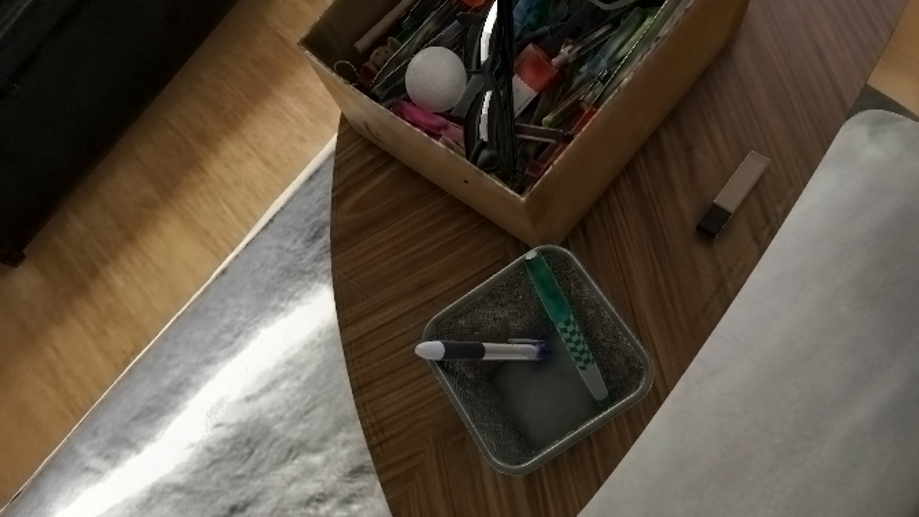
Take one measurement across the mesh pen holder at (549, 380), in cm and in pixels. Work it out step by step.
Real span ≈ 10.0 cm
Opposite edges: (484, 282), (587, 436)
Span in pixels = √((587 − 484)² + (436 − 282)²) = 185 px
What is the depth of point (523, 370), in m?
0.448
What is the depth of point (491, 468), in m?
0.442
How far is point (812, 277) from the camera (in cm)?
70.7
